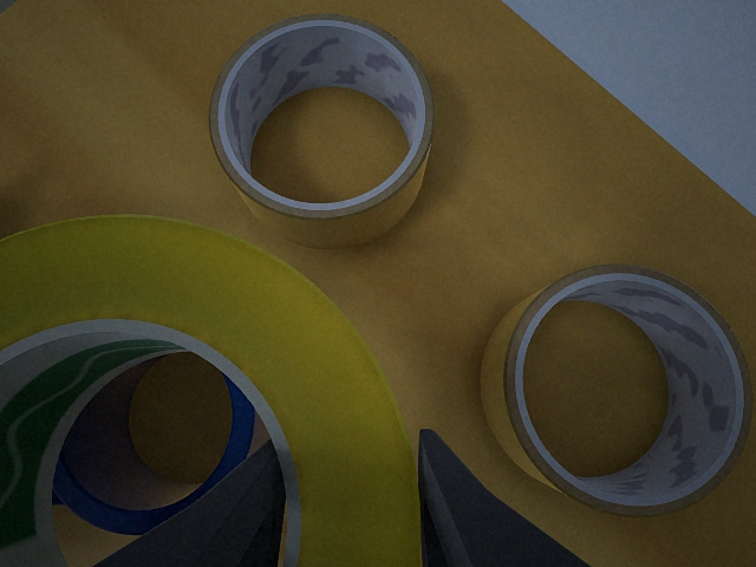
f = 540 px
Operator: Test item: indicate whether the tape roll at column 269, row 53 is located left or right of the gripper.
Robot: Left, I think.
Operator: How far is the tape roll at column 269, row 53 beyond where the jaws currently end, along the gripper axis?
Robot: 15cm from the fingertips.
